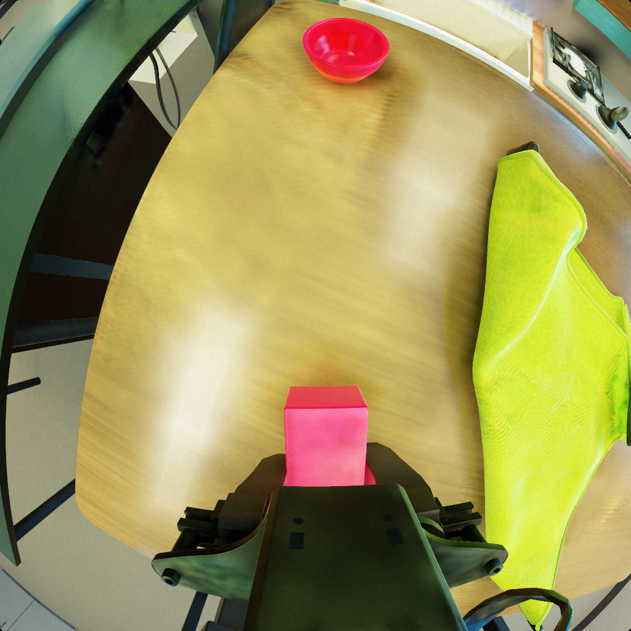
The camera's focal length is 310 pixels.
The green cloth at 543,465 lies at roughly 5.5 in from the camera.
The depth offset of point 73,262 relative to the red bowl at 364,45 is 9.8 in.
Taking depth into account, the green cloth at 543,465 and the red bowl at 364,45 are 11.1 in apart.
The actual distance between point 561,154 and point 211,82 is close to 9.5 in.
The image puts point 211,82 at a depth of 5.6 in.
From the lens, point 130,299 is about 5.8 in away.
